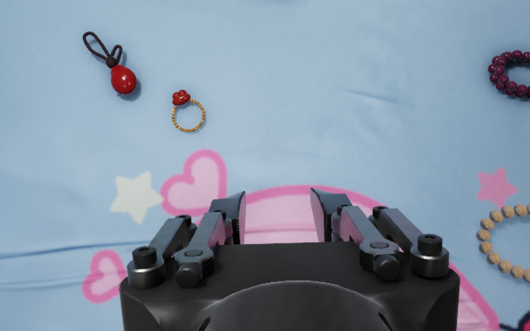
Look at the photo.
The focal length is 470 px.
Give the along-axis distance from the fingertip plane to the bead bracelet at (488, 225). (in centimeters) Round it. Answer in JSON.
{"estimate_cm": 3}
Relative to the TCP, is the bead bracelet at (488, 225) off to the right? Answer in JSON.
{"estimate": true}
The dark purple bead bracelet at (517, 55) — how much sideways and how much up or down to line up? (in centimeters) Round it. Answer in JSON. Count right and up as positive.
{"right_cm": 16, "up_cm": 7}
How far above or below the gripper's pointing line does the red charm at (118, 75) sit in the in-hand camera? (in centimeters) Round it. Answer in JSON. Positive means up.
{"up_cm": 6}
